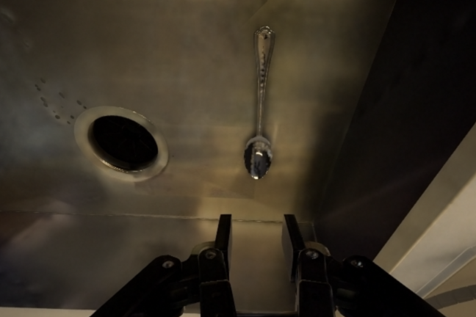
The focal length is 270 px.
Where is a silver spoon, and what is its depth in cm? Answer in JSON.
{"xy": [264, 36], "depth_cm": 24.5}
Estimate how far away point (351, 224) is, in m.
0.292
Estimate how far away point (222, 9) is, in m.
0.233
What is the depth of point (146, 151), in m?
0.380
